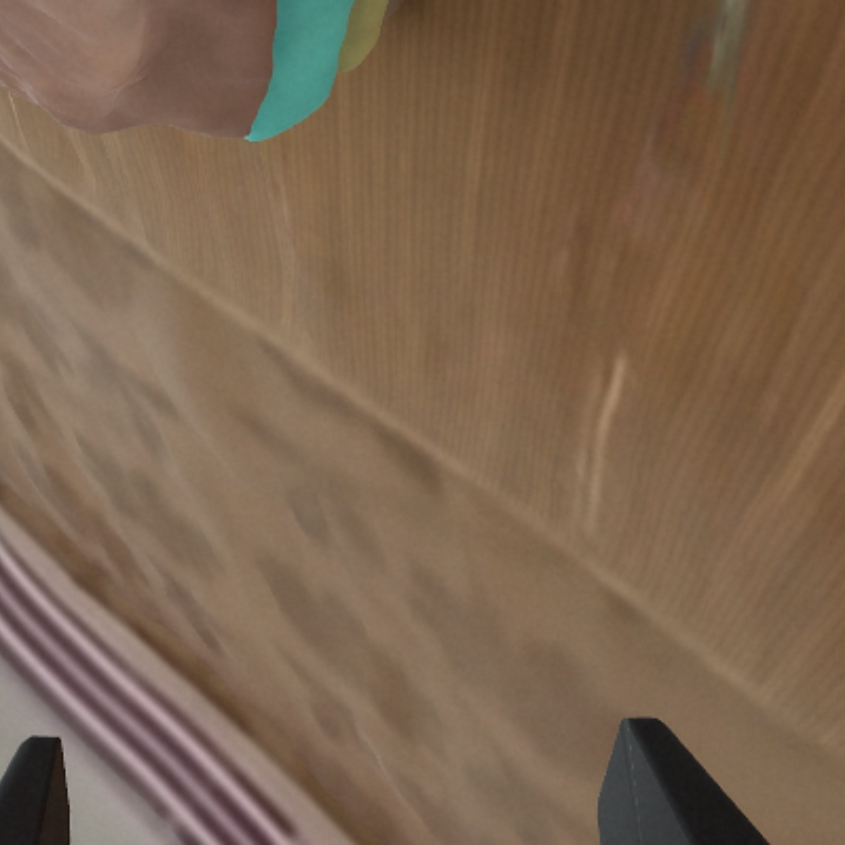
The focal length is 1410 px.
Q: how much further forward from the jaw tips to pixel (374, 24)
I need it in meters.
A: 0.299 meters
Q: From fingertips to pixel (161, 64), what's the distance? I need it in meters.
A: 0.239 meters
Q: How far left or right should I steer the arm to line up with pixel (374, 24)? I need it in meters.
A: 0.033 meters to the right
